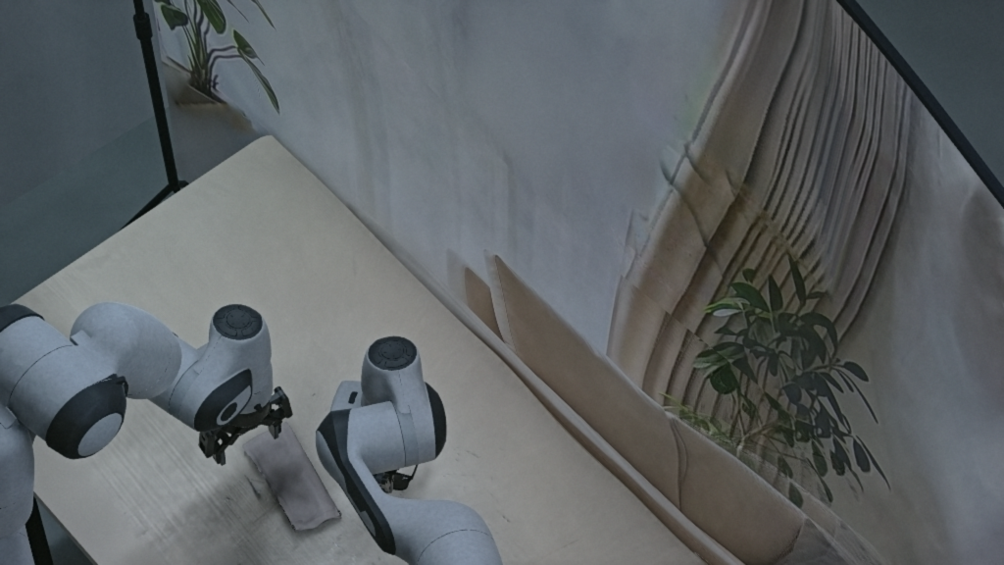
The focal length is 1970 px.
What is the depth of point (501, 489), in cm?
307.8
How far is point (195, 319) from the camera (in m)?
3.236
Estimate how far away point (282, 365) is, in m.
3.192
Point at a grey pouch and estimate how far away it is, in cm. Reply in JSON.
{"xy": [279, 455], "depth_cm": 307.5}
